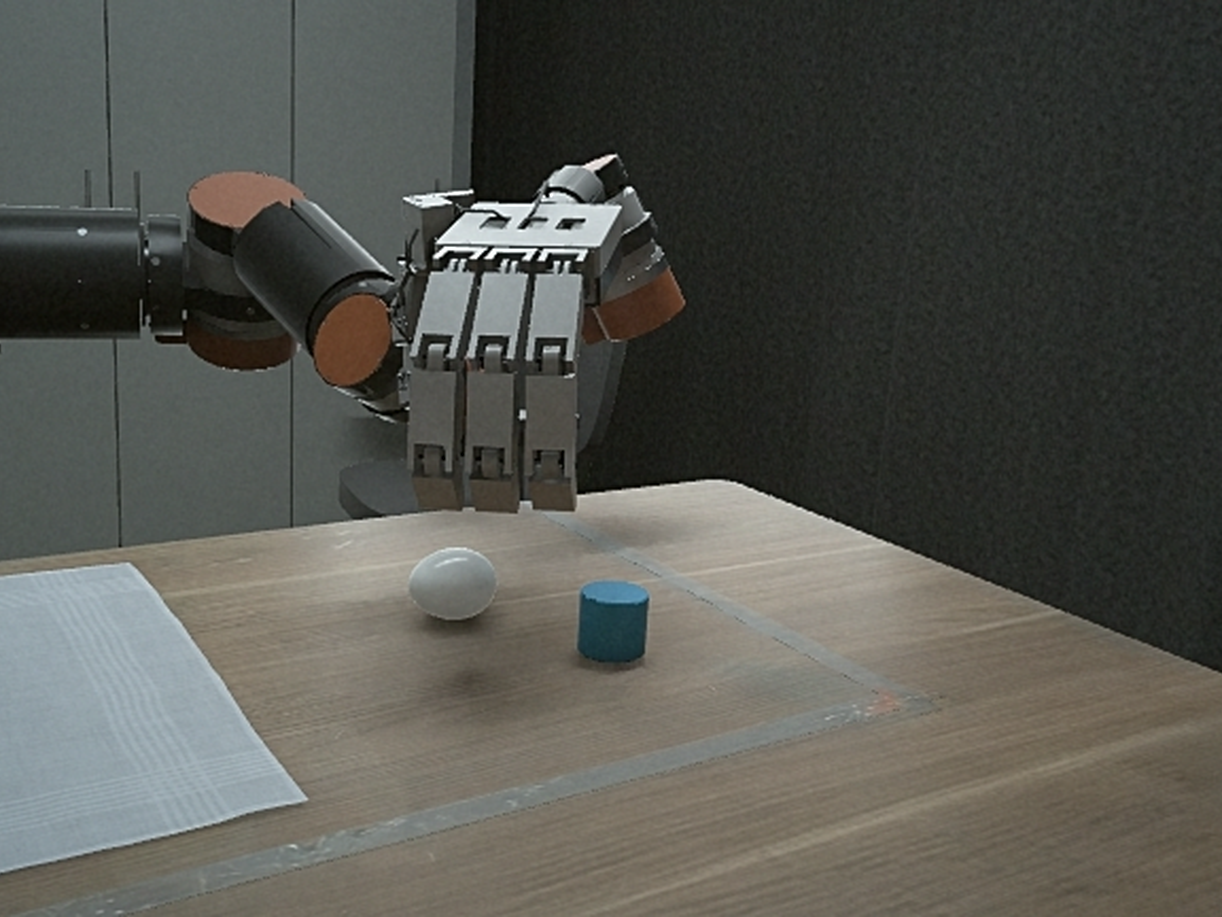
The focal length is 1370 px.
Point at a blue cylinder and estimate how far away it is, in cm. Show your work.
Location: (603, 603)
Edges: (613, 581), (613, 661)
Apparent span = 661 - 581 = 80 px
Physical span ~ 5.2 cm
Distance from the camera = focal length * physical span / apparent span = 1370 * 5.2 / 80 = 89.0 cm
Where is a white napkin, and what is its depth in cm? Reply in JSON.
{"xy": [121, 720], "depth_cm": 72.7}
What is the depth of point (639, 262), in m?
1.05
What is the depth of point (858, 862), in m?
0.62
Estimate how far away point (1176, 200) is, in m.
2.13
